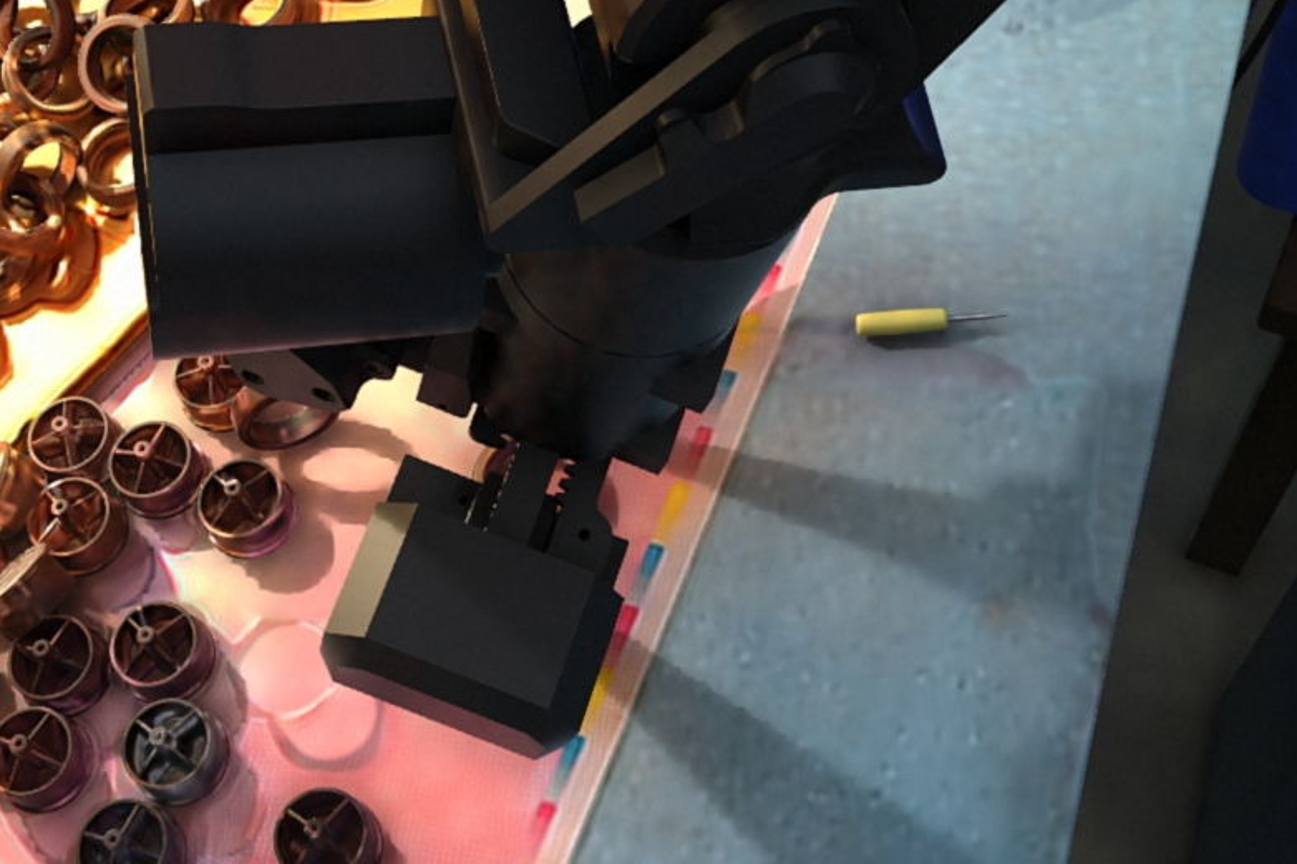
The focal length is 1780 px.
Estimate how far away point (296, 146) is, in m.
0.306
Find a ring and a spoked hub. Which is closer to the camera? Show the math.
Ring: at (62, 5), depth ~ 59.1 cm
Spoked hub: at (261, 516), depth ~ 51.7 cm
Comparison: 51.7 < 59.1
Answer: spoked hub
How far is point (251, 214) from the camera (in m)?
0.304
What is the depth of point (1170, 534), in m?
1.170
